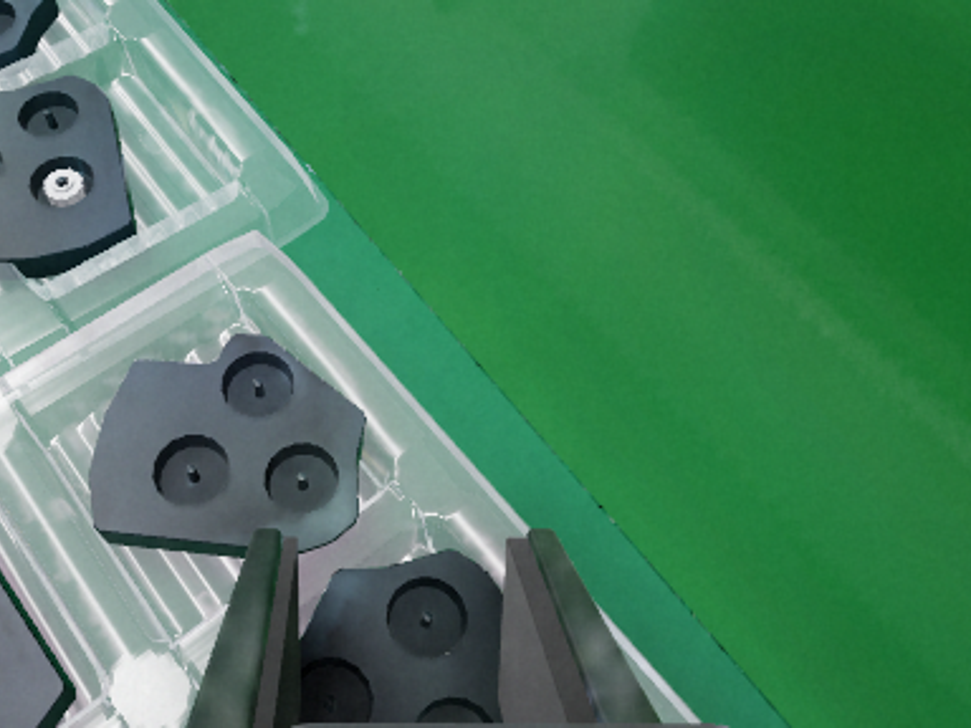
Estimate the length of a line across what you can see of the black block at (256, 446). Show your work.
Physical size ~ 4.7 cm
Edges: (98, 434), (361, 455)
Apparent size = sqrt((361 - 98)**2 + (455 - 434)**2) = 264 px
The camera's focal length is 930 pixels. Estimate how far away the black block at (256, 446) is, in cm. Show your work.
Depth = focal length * physical size / apparent size = 930 * 4.7 / 264 = 16.6 cm
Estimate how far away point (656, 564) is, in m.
0.167
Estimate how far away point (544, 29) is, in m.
0.231
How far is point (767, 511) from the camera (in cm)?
17.1
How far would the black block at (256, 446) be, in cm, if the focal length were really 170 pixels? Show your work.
Depth = focal length * physical size / apparent size = 170 * 4.7 / 264 = 3.0 cm
